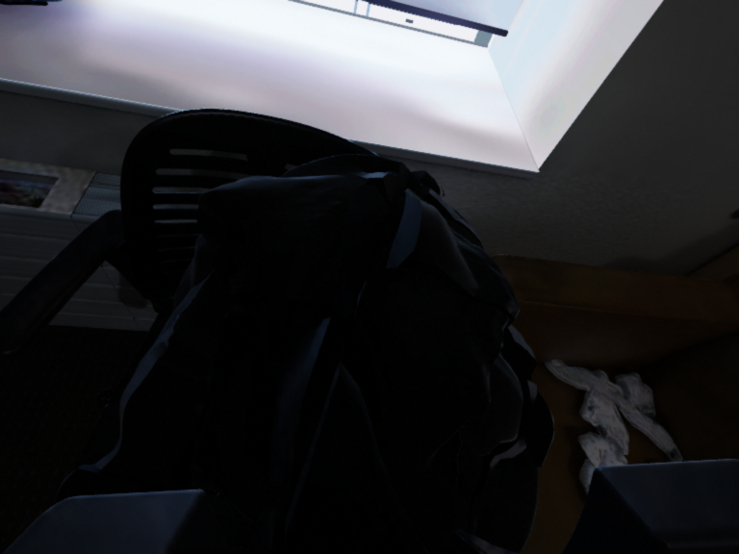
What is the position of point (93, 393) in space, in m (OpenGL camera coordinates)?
(-0.764, -0.324, -1.034)

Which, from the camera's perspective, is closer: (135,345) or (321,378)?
(321,378)

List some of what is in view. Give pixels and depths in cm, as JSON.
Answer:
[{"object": "sock", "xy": [653, 430], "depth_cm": 81.7}]

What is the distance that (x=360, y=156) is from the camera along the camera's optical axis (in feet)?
1.030

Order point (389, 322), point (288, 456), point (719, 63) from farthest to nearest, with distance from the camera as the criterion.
point (719, 63) → point (288, 456) → point (389, 322)

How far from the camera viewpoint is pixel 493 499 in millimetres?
190

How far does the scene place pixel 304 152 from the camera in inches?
19.19

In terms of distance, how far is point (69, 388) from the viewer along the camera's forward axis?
1029mm

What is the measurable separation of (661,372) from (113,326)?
4.468ft

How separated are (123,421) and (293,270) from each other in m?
0.085

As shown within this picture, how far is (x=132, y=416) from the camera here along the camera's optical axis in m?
0.135

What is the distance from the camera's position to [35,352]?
1.059m

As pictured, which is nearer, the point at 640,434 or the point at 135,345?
the point at 640,434

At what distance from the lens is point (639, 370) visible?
0.938m

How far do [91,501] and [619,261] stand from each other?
122.3 centimetres

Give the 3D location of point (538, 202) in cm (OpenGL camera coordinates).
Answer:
(37.7, 16.6, -83.3)

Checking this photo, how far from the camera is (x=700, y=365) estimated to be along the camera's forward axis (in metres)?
0.806

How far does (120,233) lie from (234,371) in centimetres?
39.5
